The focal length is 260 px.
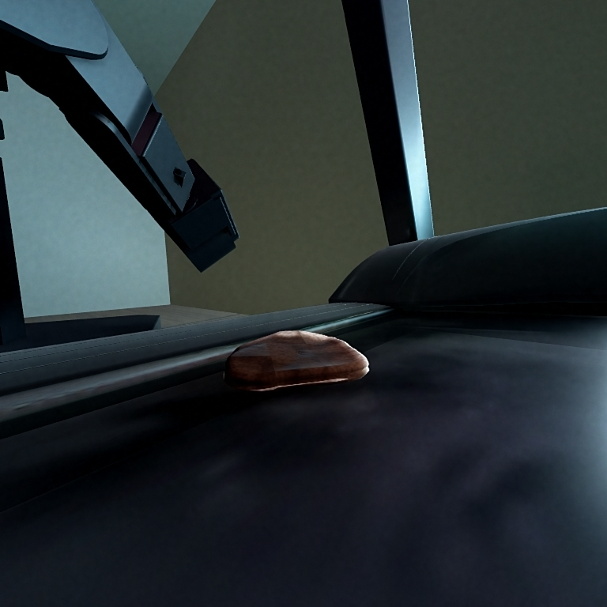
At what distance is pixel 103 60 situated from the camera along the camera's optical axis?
21.4 centimetres

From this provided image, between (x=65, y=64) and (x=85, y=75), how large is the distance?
0.038 feet

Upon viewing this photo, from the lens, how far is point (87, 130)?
0.242m

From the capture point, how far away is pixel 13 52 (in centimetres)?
17.2

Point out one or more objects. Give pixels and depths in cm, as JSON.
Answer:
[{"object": "brown cream slab", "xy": [299, 360], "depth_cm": 17.3}]

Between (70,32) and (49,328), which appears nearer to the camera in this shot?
(70,32)

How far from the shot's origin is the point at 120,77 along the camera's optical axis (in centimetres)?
23.0

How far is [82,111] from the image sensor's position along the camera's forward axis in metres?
0.222

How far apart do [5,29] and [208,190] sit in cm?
23.3

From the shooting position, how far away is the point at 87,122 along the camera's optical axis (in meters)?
0.233

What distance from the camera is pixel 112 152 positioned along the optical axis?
0.265 m

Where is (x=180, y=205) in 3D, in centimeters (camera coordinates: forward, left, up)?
(35.8, 17.1, 13.6)

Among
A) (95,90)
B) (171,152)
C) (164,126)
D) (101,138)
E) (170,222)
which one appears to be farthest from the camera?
(170,222)

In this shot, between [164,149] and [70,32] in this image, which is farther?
[164,149]

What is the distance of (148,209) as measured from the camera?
36.2cm

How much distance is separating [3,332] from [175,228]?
39.8 centimetres

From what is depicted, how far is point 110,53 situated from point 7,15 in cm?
8.0

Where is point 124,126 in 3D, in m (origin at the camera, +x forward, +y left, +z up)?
(0.241, 0.167, 0.166)
